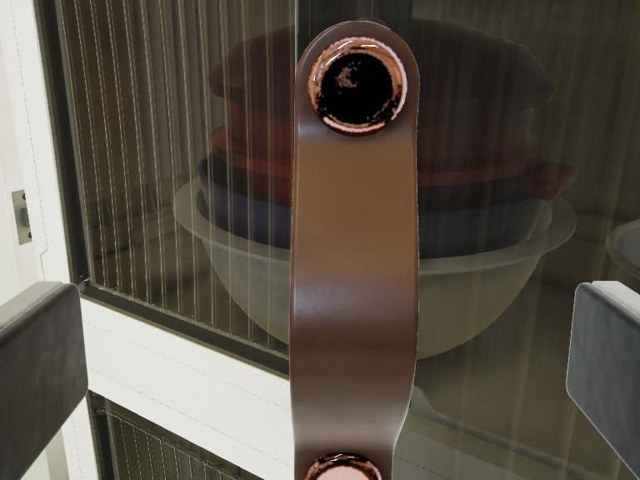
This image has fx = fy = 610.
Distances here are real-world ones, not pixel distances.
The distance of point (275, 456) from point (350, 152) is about 0.22 m.
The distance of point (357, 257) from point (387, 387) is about 0.02 m.
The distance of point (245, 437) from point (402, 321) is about 0.22 m.
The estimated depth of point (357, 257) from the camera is 0.09 m.
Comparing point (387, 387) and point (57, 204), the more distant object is point (57, 204).
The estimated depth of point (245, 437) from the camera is 0.29 m.
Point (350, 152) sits 0.10 m from the camera.
